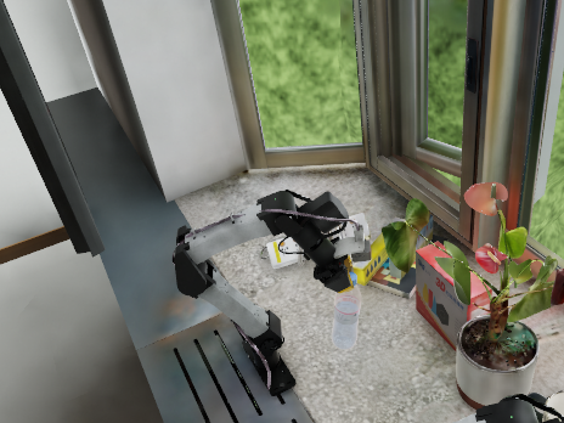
Taking depth into account, the potted plant located at (496, 371) and the clear water bottle located at (344, 338) are 0.4 meters apart.
The camera depth at point (259, 319) is 1.4 meters.
As for the potted plant located at (496, 371) and point (68, 407), the farther away is point (68, 407).
The z-distance from the camera to the clear water bottle located at (344, 338) is 1.4 meters.
From the lens, point (227, 417) is about 1.4 meters away.
The distance between the lens and point (204, 371) is 1.5 meters.
